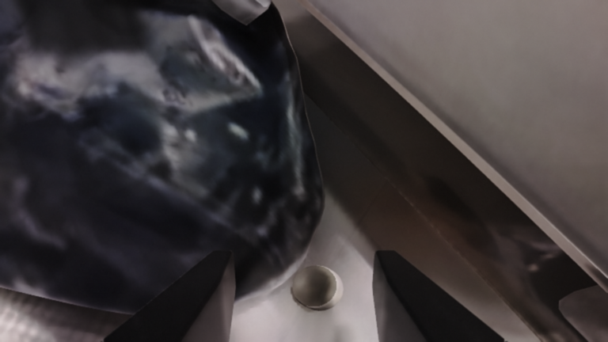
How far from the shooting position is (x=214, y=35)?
0.142 m

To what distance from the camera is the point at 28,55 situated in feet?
0.417

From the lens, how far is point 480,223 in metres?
0.150

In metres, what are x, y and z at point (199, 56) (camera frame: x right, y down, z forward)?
(-0.033, -0.036, 0.142)

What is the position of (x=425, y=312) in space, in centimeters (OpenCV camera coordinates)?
(1.9, 2.2, 6.9)

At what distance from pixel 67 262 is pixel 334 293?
7.2 cm

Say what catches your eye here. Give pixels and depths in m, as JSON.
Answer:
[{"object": "small round disc", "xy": [307, 283], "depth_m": 0.134}]

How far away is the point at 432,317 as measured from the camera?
68 millimetres

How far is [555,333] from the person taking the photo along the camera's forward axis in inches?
5.00

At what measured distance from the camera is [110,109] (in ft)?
0.408

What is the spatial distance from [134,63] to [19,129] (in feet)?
0.120

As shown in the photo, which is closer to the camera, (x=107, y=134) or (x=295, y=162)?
(x=107, y=134)

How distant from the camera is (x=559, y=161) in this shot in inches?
3.00

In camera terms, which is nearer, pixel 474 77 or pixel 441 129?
pixel 474 77

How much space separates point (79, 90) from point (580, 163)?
0.126 meters

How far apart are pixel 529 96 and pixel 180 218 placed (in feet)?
0.281

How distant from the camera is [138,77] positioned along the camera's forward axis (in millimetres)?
133

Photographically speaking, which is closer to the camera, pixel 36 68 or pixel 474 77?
pixel 474 77
